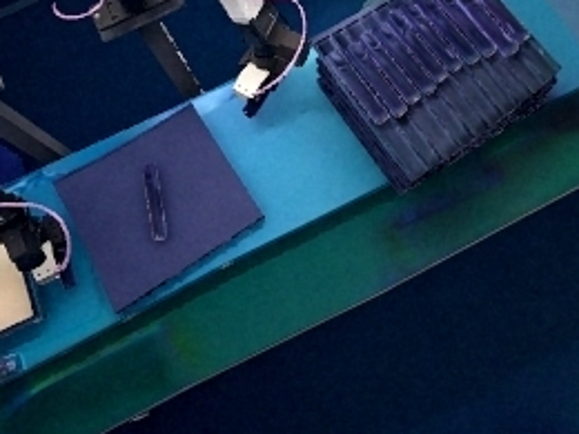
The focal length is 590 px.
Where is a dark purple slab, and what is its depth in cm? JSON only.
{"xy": [99, 201], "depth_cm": 138.0}
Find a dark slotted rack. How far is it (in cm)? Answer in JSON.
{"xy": [508, 79], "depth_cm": 122.3}
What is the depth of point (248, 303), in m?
1.37
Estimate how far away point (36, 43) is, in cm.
255.6
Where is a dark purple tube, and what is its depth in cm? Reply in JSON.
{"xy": [370, 105], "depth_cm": 118.6}
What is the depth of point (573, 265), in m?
2.04
